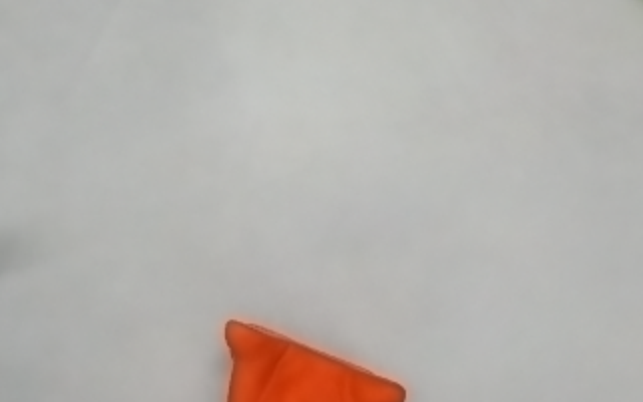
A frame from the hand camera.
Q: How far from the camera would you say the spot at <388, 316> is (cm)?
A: 26.7
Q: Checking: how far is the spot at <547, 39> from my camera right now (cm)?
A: 34.8
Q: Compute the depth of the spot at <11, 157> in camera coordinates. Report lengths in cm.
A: 27.4
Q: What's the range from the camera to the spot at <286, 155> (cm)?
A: 29.5
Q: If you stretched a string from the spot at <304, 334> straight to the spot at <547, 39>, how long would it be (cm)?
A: 20.7
